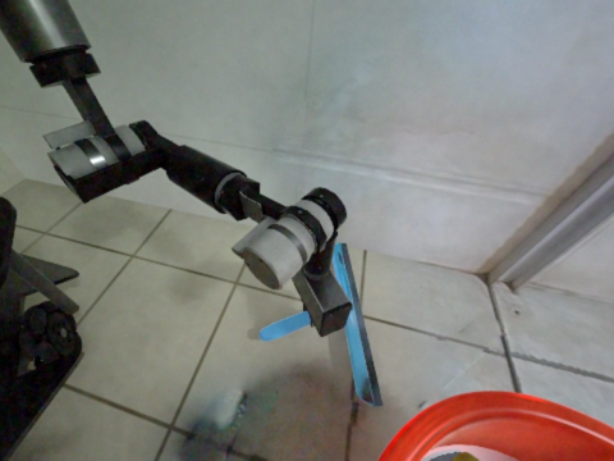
Quick one: the spot at [342, 265] nearer the lens than the spot at [39, 64]? Write 1 for yes and 0 for no.
Answer: 0
how much further back is the blue plastic squeegee near [363, 373] compared to the spot at [91, 182]
Answer: 14.9 cm.
What is the direct line distance between the spot at [76, 147] and the blue plastic squeegee near [363, 373]?
Answer: 57.5 cm.
Not the pixel distance, the real one: how far is the spot at [91, 182] from the spot at [340, 299]?
Answer: 38.3 cm.
Tell me how far it is between the spot at [85, 108] and the spot at [39, 64].
Answer: 6.1 cm.
